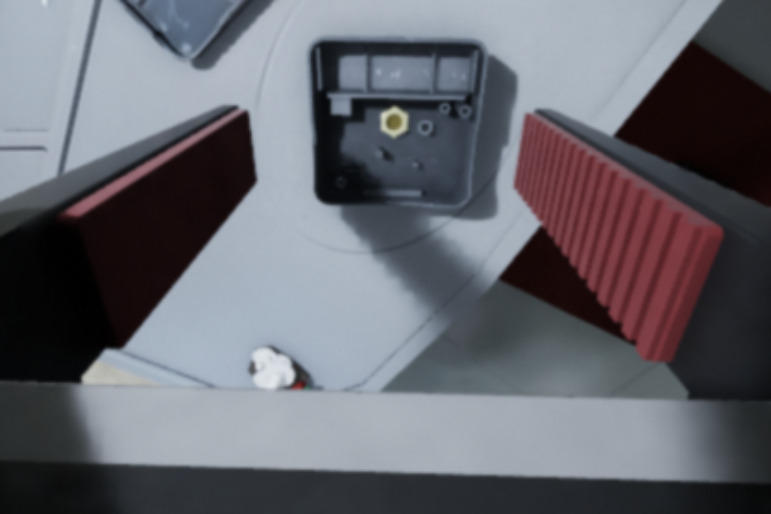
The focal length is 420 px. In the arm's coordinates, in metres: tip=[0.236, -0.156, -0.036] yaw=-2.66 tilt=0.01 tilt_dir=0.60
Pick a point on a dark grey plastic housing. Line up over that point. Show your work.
Dark grey plastic housing: pixel (394, 132)
Going straight down, the gripper lands at: (386, 122)
Offset right in the image ~ 0.003 m
Offset up in the image ~ -0.004 m
Image right, in the arm's axes = (cos(yaw), sin(yaw)) = (cos(-2.66), sin(-2.66)) = (-0.886, -0.463)
Image up, in the arm's axes = (-sin(yaw), cos(yaw)) = (0.463, -0.886)
Move = offset right * image right + offset up * image up = 0.003 * (-0.886, -0.463) + (-0.004) * (0.463, -0.886) = (-0.005, 0.002) m
New position = tip + move = (0.236, -0.156) + (-0.005, 0.002) = (0.231, -0.154) m
Distance to move = sqrt((-0.005)**2 + 0.002**2) = 0.005 m
Already lined up (within 0.02 m)? 0.005 < 0.02, so yes
